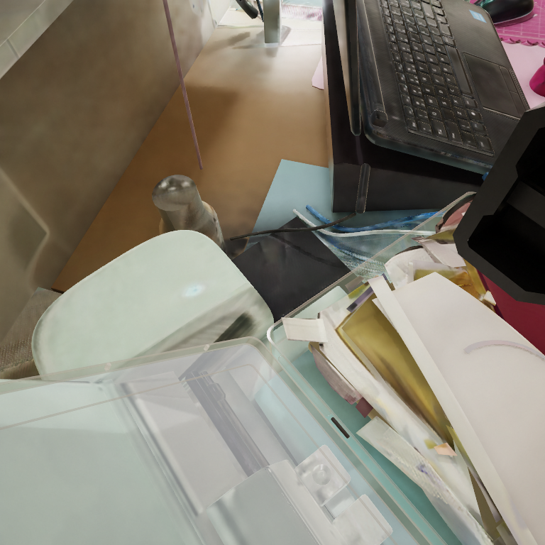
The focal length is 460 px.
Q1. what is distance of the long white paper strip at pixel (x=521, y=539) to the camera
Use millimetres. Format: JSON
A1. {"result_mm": 269}

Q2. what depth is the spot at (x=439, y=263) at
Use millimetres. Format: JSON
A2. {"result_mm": 396}

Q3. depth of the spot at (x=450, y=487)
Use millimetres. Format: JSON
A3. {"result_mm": 300}

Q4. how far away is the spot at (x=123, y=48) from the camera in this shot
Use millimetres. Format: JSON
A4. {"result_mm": 569}

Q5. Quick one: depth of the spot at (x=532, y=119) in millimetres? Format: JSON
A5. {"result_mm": 127}

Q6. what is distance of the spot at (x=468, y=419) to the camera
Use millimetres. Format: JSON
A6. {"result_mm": 310}

